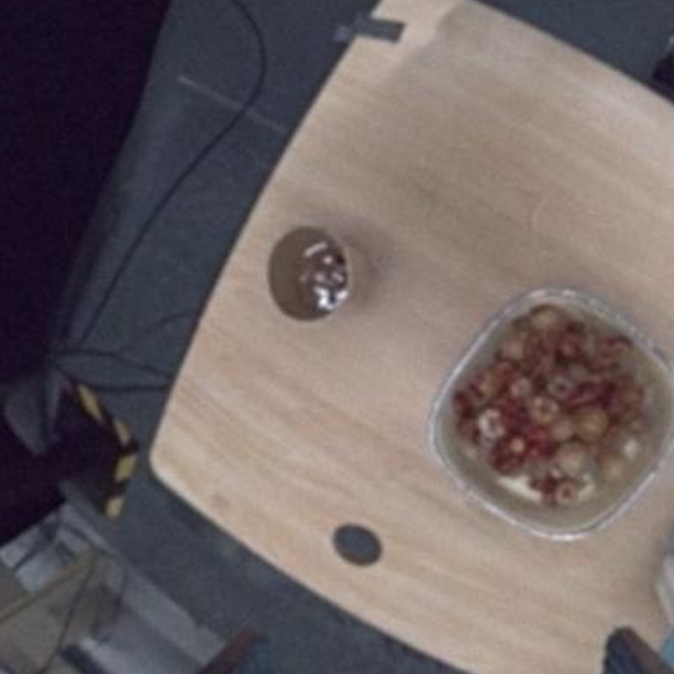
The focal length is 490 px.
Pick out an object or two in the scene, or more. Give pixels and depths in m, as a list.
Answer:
- brown paper cup (322, 289): 0.407 m

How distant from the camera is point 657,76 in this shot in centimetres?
72.6

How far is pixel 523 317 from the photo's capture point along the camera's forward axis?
0.276m

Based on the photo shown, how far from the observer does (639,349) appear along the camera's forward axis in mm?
252

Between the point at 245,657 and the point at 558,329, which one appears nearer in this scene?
the point at 245,657

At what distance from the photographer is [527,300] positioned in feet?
0.864

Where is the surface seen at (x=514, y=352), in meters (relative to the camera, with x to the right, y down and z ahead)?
(0.106, 0.010, 0.277)

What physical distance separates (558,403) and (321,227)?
0.670 ft

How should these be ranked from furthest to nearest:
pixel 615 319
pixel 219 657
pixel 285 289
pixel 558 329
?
pixel 285 289 → pixel 558 329 → pixel 615 319 → pixel 219 657

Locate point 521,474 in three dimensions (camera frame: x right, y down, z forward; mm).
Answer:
(124, 96, 308)

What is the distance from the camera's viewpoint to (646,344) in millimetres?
242

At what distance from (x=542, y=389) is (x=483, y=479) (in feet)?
0.240

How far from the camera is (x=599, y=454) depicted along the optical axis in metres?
0.281

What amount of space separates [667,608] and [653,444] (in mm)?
211

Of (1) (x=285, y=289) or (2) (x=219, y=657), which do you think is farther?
(1) (x=285, y=289)

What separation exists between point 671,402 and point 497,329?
4.78 inches

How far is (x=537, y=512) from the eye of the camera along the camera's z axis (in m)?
0.287

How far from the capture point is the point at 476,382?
11.20 inches
